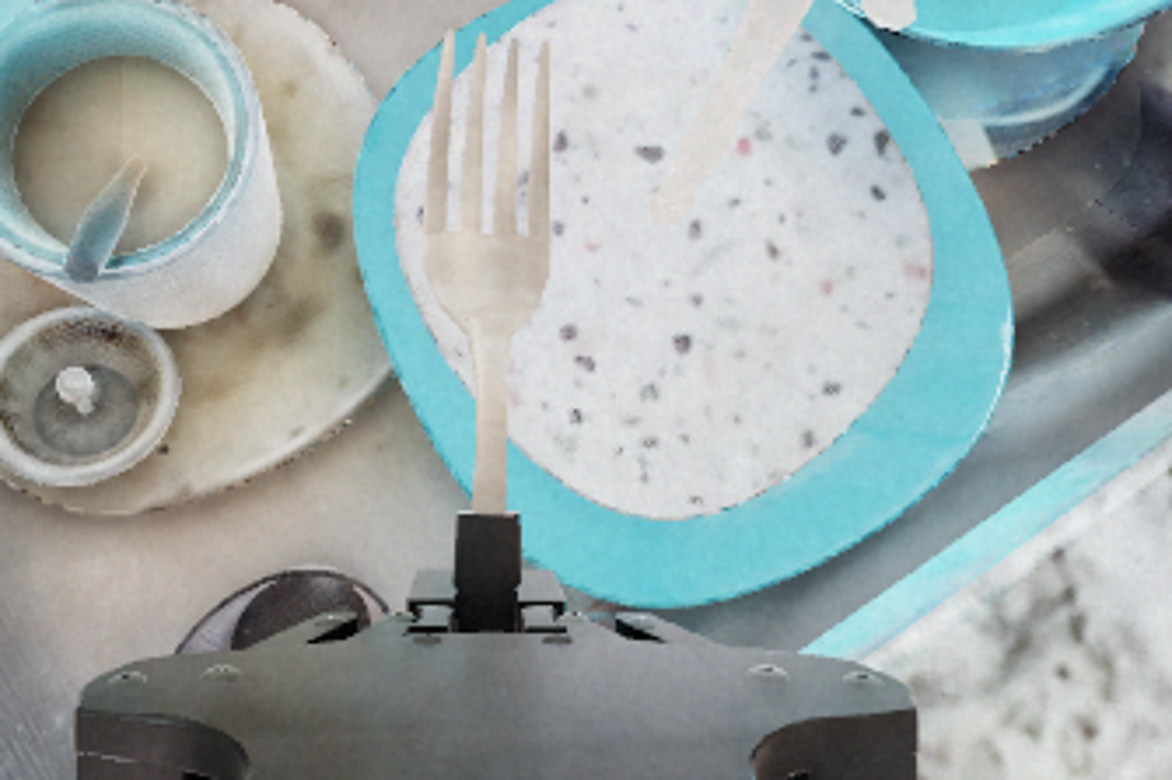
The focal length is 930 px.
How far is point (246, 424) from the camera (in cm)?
32.6
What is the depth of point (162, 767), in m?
0.090
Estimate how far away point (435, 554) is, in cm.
33.3
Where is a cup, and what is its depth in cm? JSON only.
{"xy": [57, 71], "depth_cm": 27.5}
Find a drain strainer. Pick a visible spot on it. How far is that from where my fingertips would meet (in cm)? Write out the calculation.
Where the fingertips would meet: pixel (483, 619), depth ≈ 16.4 cm
Drain strainer: pixel (103, 390), depth ≈ 32.3 cm
Forward = object depth - fingertip depth = 32.3 - 16.4 = 15.9 cm
Right of the fingertips ≈ -13.1 cm
Down from the fingertips ≈ -1.9 cm
Total distance = sqrt(forward^2 + right^2 + down^2) = sqrt(15.9^2 + (-13.1)^2 + (-1.9)^2) = 20.7 cm
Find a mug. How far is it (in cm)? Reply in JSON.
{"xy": [183, 288], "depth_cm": 27.7}
